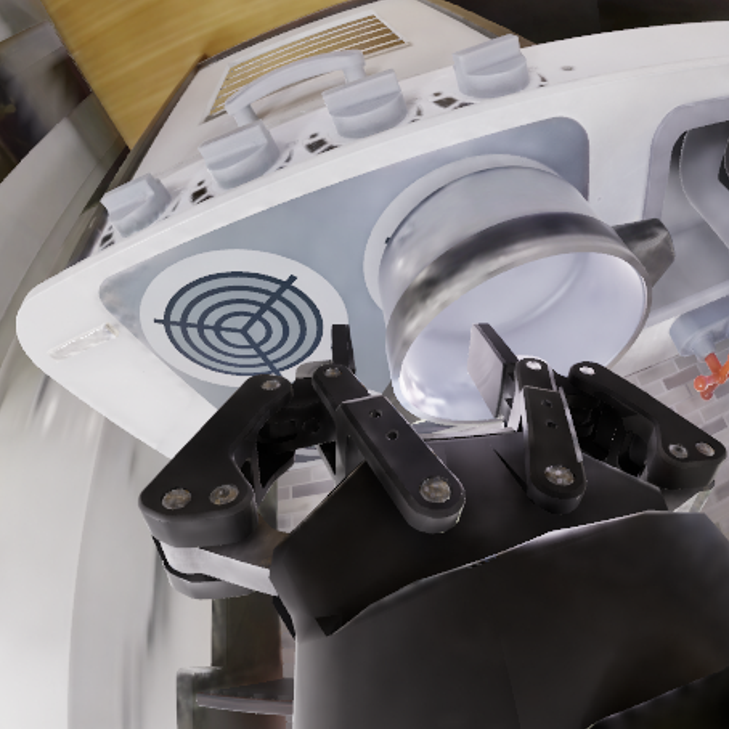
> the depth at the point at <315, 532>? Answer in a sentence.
The distance from the camera to the point at <315, 532> is 7.3 cm.
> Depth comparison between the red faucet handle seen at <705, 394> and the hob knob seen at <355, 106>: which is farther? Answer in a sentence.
Given the red faucet handle seen at <705, 394> and the hob knob seen at <355, 106>, the farther one from the lens is the red faucet handle.
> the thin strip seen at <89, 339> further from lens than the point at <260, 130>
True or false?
True.
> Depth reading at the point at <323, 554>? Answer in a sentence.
The camera is separated from the point at <323, 554> by 6.9 cm.
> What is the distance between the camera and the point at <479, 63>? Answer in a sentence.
The estimated depth of the point at <479, 63> from the camera is 17.2 cm.
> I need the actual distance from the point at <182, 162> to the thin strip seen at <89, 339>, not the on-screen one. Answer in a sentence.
The estimated distance from the thin strip seen at <89, 339> to the point at <182, 162> is 13.7 cm.
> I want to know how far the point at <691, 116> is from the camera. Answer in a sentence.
The depth of the point at <691, 116> is 14.5 cm.
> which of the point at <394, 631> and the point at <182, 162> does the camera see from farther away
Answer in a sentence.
Comparing the point at <182, 162> and the point at <394, 631>, the more distant object is the point at <182, 162>.
